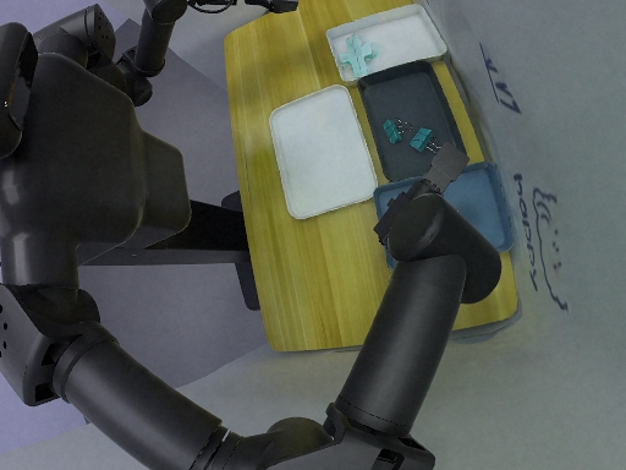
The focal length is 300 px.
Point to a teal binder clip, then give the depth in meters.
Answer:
(418, 145), 0.606 meters

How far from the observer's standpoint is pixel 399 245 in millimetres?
279

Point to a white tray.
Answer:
[327, 175]

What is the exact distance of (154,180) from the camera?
0.43m

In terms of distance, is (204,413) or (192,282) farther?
(192,282)

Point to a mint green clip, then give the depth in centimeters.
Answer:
[352, 60], 67.7 centimeters

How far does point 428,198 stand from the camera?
0.28 meters

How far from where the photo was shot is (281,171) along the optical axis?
28.74 inches

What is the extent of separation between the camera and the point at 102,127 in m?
0.32

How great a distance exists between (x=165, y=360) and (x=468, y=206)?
2052mm

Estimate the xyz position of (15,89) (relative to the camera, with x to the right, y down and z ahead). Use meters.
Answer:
(-0.264, -0.128, 0.152)

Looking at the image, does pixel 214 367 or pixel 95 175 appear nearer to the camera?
pixel 95 175

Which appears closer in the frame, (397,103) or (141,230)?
(141,230)

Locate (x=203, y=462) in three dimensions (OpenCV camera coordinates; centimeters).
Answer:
(-9.0, 18.6, 18.8)

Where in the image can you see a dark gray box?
[415,97]

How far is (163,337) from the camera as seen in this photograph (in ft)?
5.98

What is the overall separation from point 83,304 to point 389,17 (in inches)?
35.08

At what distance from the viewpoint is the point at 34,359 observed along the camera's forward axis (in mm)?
159

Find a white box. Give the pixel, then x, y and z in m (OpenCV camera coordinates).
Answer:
[394, 37], at (0.212, -0.515, 0.655)

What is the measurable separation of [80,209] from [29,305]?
0.12 meters

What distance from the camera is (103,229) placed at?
307 millimetres

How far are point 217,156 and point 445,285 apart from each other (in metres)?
1.73
